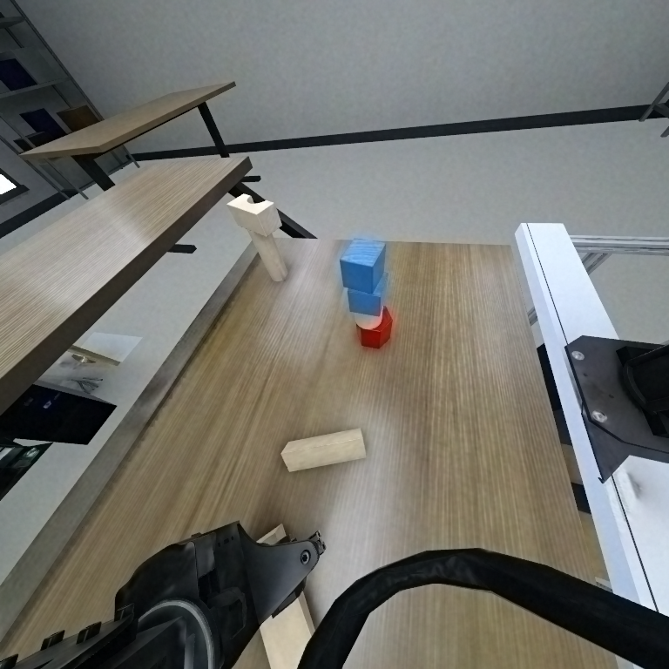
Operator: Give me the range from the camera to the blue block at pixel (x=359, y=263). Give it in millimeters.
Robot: Somewhere near 156 millimeters.
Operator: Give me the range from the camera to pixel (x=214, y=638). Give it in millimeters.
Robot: Somewhere near 76 millimeters.
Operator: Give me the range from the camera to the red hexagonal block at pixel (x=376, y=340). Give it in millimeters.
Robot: Somewhere near 242 millimeters.
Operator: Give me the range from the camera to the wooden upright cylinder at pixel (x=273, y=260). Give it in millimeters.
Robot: Somewhere near 318 millimeters.
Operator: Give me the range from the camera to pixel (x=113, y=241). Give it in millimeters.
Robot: Somewhere near 222 millimeters.
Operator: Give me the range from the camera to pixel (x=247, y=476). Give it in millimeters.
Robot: Somewhere near 205 millimeters.
